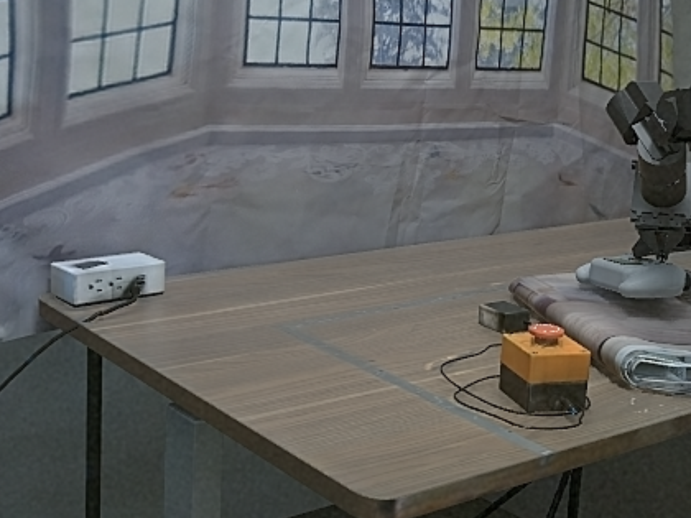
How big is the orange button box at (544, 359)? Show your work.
Physical size ≈ 9.5 cm
Edges: (541, 412), (547, 324)
Apparent size = √((547 − 541)² + (412 − 324)²) = 88 px
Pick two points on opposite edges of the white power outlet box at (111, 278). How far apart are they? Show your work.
Physical size ≈ 15.3 cm
Edges: (51, 286), (164, 272)
Apparent size = √((164 − 51)² + (286 − 272)²) = 114 px
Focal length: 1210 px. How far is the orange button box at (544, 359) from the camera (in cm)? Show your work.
Distance = focal length × physical size ÷ apparent size = 1210 × 9.5 ÷ 88 = 130.6 cm
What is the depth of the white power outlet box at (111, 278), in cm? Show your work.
Distance = focal length × physical size ÷ apparent size = 1210 × 15.3 ÷ 114 = 162.4 cm
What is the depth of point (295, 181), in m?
1.854
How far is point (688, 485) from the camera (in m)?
2.584
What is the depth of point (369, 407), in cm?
128.2
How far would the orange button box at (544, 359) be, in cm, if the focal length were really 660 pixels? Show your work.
Distance = focal length × physical size ÷ apparent size = 660 × 9.5 ÷ 88 = 71.2 cm
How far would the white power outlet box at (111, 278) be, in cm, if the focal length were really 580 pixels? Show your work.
Distance = focal length × physical size ÷ apparent size = 580 × 15.3 ÷ 114 = 77.8 cm
